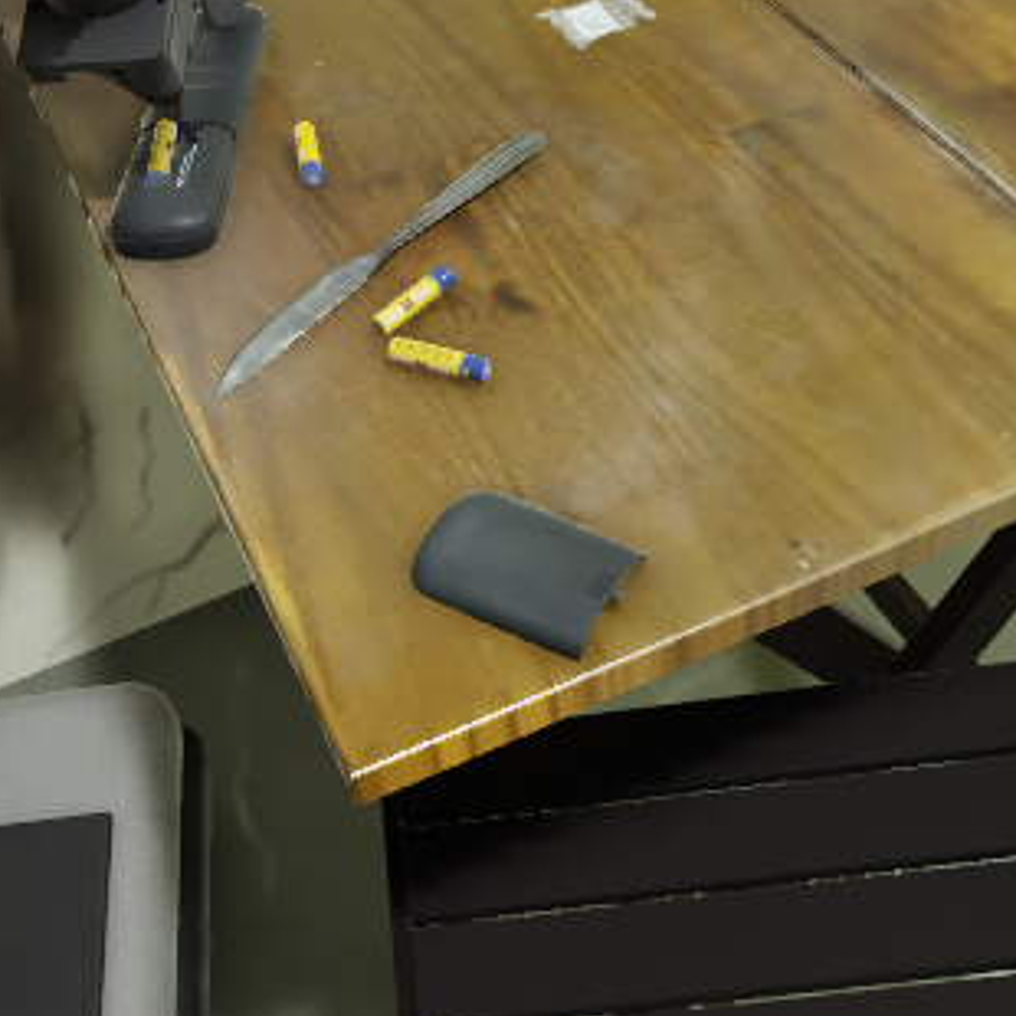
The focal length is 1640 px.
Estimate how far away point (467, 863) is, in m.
0.862
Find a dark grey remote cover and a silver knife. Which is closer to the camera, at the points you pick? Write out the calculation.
Dark grey remote cover: at (499, 568), depth ≈ 59.1 cm
Silver knife: at (276, 326), depth ≈ 71.9 cm
Comparison: 59.1 < 71.9
Answer: dark grey remote cover
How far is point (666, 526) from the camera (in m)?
0.610
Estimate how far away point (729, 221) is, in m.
0.726
